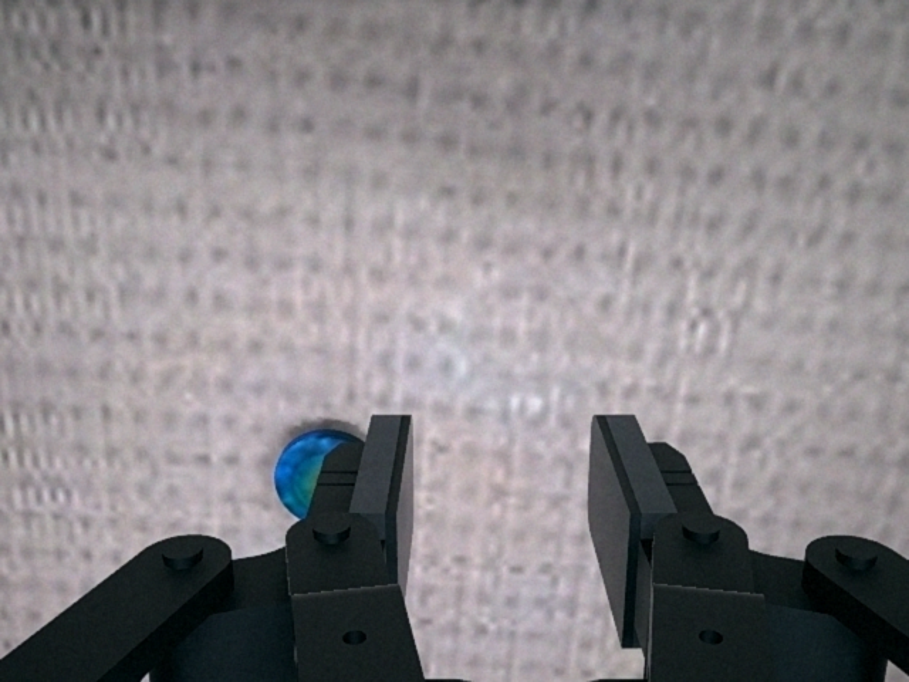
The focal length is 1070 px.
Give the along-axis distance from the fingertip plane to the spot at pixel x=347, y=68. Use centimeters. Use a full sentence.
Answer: Along where the gripper points, the separation between its tips and the spot at pixel x=347, y=68 is 8.8 cm.
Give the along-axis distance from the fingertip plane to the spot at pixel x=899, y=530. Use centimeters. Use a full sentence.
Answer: Along where the gripper points, the separation between its tips and the spot at pixel x=899, y=530 is 9.1 cm.
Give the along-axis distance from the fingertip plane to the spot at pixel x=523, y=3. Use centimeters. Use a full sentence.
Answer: Along where the gripper points, the separation between its tips and the spot at pixel x=523, y=3 is 8.6 cm.
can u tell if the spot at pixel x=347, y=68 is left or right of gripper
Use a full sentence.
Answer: For alignment with the spot at pixel x=347, y=68, the direction of travel is left.
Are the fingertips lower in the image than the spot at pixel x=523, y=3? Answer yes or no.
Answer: Yes.
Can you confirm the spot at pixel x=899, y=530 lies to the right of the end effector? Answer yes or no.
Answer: Yes
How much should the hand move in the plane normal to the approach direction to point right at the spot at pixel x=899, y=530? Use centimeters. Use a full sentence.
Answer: The in-plane displacement from the gripper axis to the spot at pixel x=899, y=530 amounts to 11.1 cm right and 6.2 cm down.
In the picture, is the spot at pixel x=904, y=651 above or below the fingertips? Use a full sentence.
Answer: The spot at pixel x=904, y=651 appears below the fingertips in the picture.
